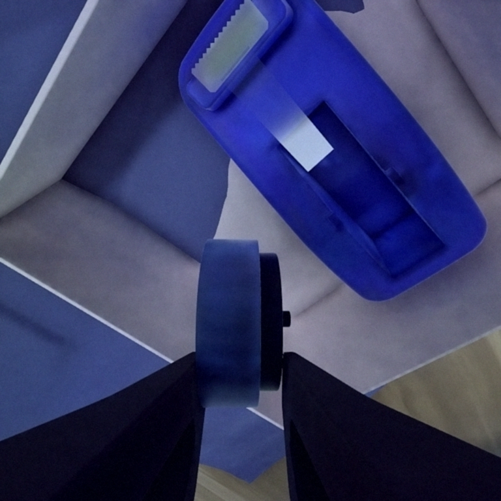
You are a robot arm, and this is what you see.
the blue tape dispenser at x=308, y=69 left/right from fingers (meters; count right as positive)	+0.020
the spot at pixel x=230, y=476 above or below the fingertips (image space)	below
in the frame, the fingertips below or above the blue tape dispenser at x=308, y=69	below
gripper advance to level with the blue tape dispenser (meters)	0.045
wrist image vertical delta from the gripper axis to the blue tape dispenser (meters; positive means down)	-0.078
